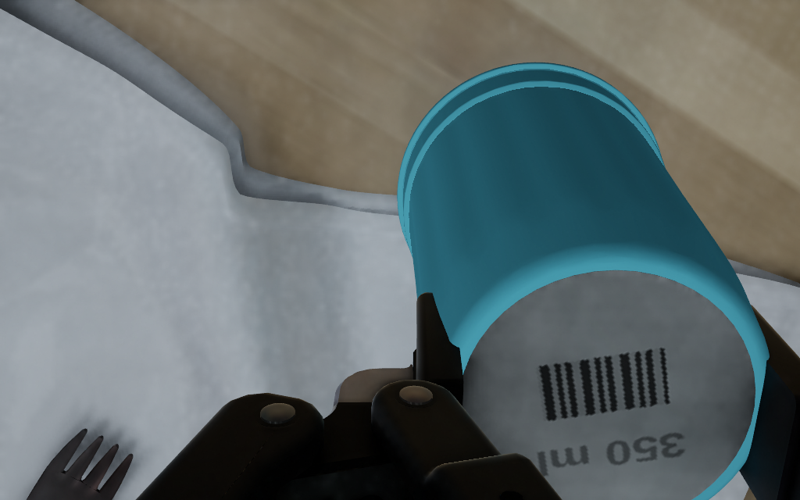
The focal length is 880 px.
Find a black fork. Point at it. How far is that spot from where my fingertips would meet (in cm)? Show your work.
Where the fingertips would meet: pixel (576, 338), depth ≈ 16.8 cm
Black fork: pixel (64, 489), depth ≈ 31.2 cm
Forward = object depth − fingertip depth = 31.2 − 16.8 = 14.4 cm
Right of the fingertips ≈ -15.3 cm
Down from the fingertips ≈ 6.8 cm
Distance = √(forward² + right² + down²) = √(14.4² + (-15.3)² + 6.8²) = 22.1 cm
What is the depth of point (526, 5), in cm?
25.5
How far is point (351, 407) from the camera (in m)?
0.127
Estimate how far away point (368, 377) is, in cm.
13.4
